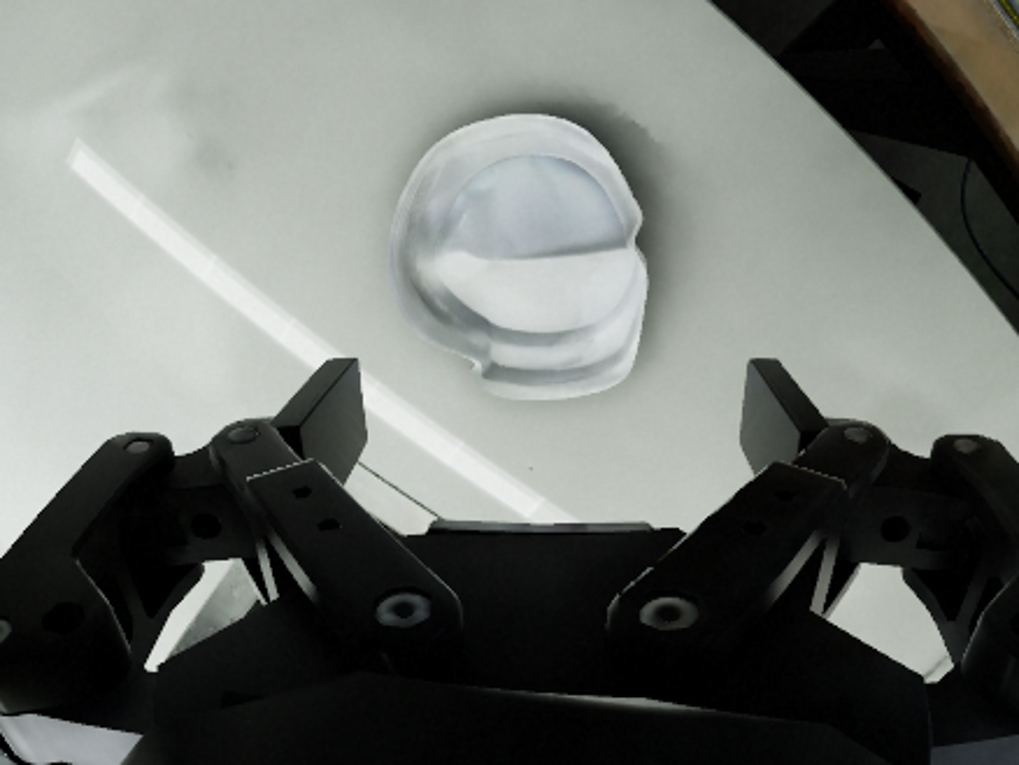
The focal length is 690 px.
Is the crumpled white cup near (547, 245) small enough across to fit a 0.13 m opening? yes
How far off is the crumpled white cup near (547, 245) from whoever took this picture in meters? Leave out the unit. 0.205
